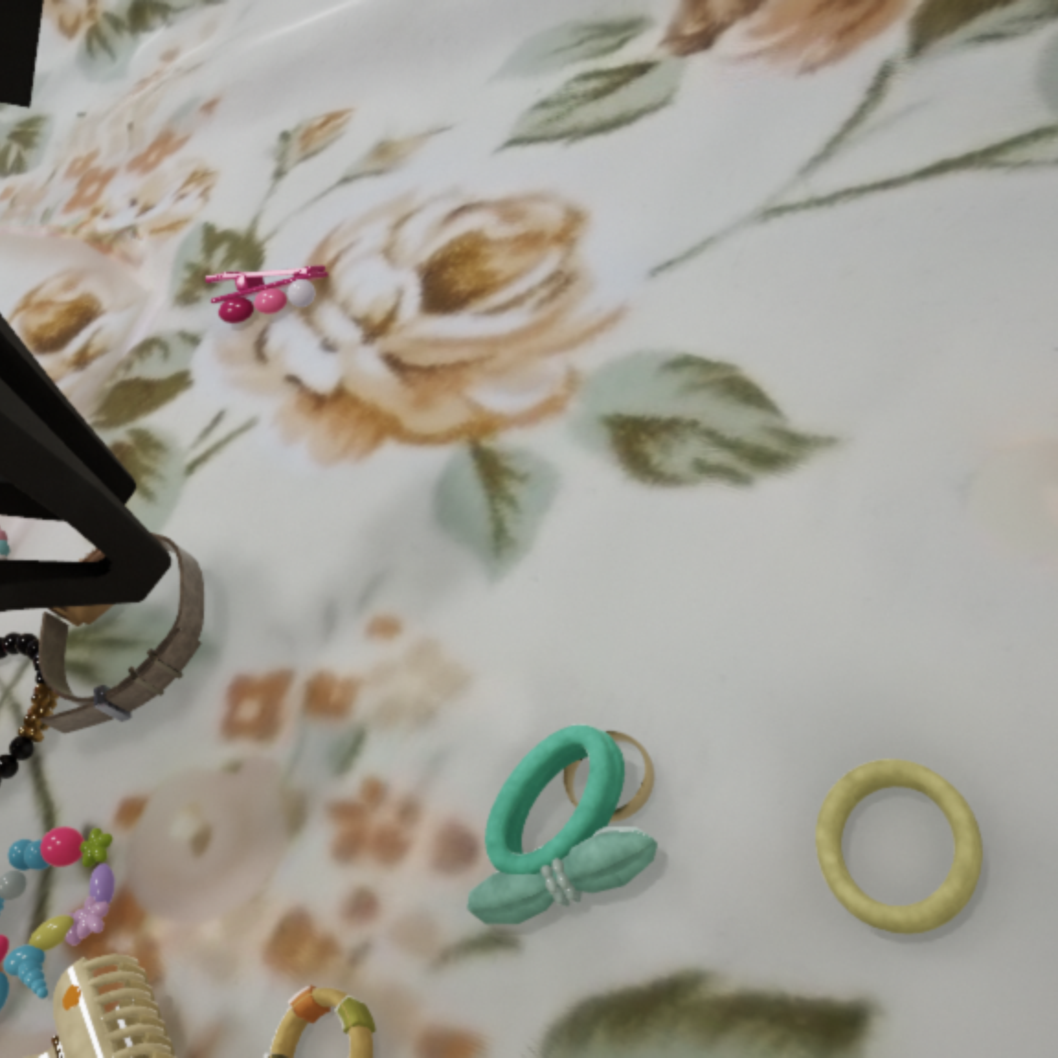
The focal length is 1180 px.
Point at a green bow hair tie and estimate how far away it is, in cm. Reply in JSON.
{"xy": [601, 856], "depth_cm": 24.7}
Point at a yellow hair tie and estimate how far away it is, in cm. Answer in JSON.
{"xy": [867, 772], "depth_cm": 23.3}
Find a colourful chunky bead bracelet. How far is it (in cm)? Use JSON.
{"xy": [28, 965], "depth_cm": 32.2}
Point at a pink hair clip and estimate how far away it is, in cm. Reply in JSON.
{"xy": [303, 276], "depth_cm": 43.3}
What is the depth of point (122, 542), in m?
0.270
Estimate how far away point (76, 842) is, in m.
0.343
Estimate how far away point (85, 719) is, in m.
0.369
